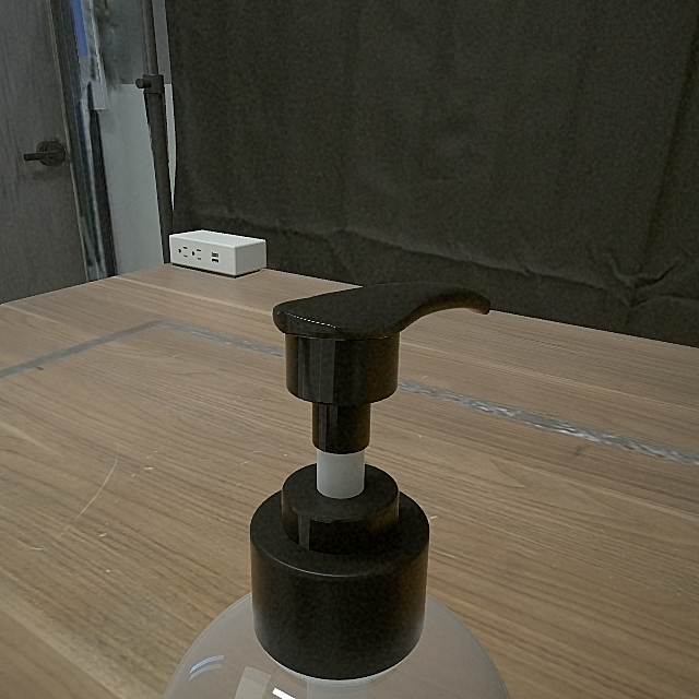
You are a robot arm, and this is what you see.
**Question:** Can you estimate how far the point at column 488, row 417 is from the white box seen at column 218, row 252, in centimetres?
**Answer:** Approximately 55 cm

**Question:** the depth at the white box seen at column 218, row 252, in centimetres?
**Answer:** Approximately 93 cm

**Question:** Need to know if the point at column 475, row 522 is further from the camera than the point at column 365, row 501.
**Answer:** Yes

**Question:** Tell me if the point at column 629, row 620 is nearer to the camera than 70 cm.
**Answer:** Yes

